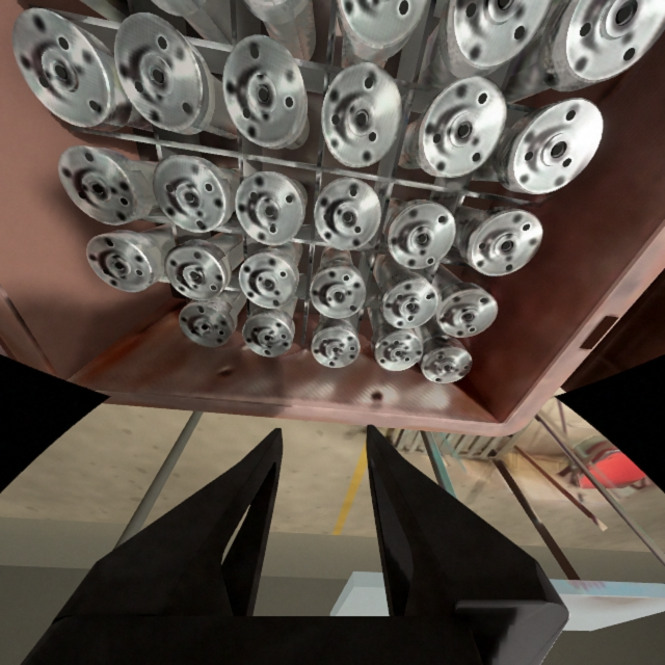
[request] Which object, the spot at (223, 605) or the spot at (167, 88), has more distance to the camera?
[reply] spot at (167, 88)
[request] Okay, the spot at (471, 18) versus the spot at (263, 345): which one's closer to the camera?
[reply] spot at (471, 18)
[request] I need to know: is the spot at (439, 126) nearer the camera than the spot at (619, 369) is?
[reply] yes
